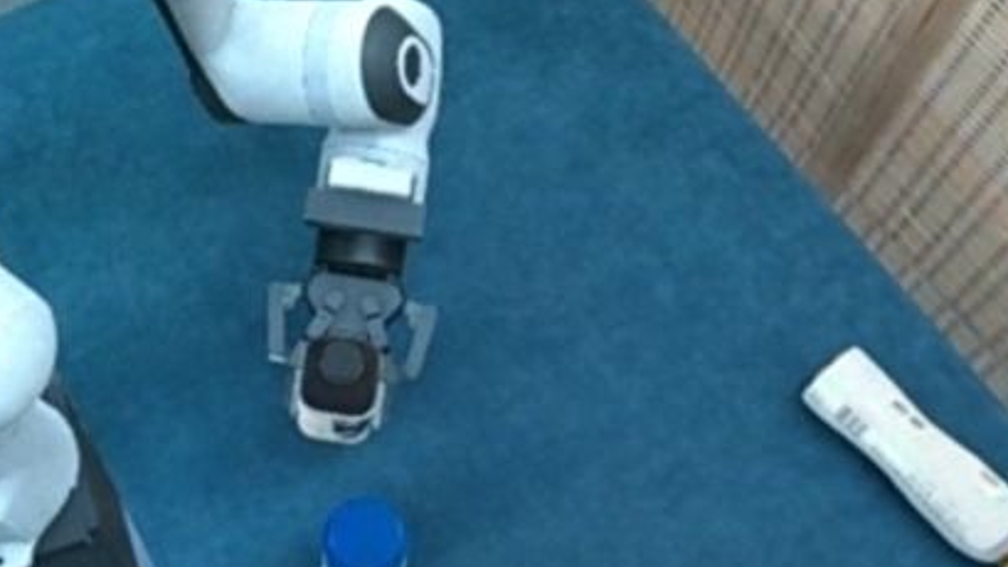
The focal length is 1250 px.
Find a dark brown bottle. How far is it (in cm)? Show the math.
Pixel: (346, 410)
Edges: (298, 383), (376, 395)
Apparent size = √((376 − 298)² + (395 − 383)²) = 79 px
Physical size ≈ 5.7 cm
Distance from the camera = focal length × physical size / apparent size = 1250 × 5.7 / 79 = 90.2 cm
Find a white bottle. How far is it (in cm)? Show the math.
Pixel: (940, 481)
Edges: (899, 488), (948, 436)
Apparent size = √((948 − 899)² + (488 − 436)²) = 71 px
Physical size ≈ 5.7 cm
Distance from the camera = focal length × physical size / apparent size = 1250 × 5.7 / 71 = 100.4 cm
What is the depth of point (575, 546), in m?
1.048
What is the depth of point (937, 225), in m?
1.457
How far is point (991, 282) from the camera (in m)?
1.429
